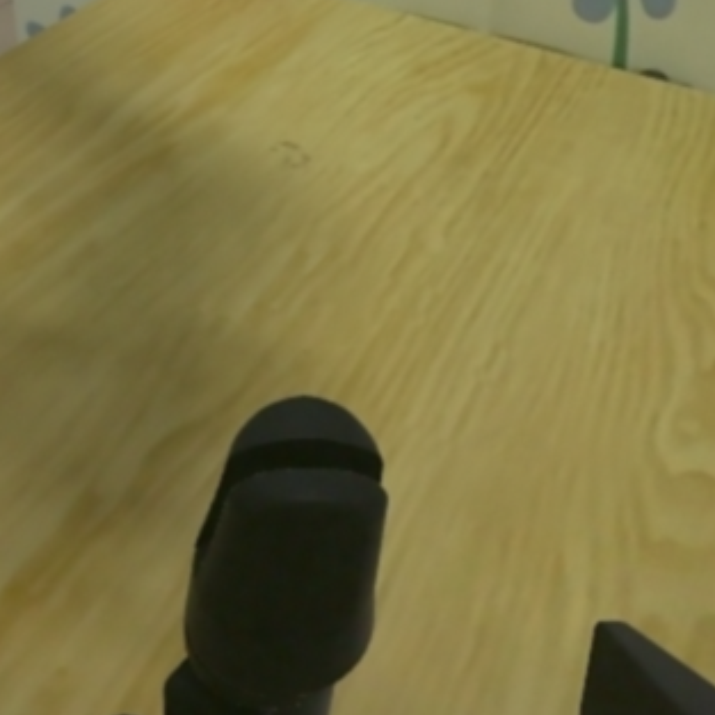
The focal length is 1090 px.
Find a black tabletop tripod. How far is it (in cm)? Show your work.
Location: (234, 713)
Edges: (187, 585), (354, 668)
Size in pixels = sqrt((354 - 187)^2 + (668 - 585)^2) = 186 px
Actual size: about 2.3 cm
Distance from the camera = focal length * actual size / size in pixels = 1090 * 2.3 / 186 = 13.5 cm
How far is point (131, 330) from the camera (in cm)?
43.7
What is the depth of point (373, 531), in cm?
11.9
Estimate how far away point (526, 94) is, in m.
0.621
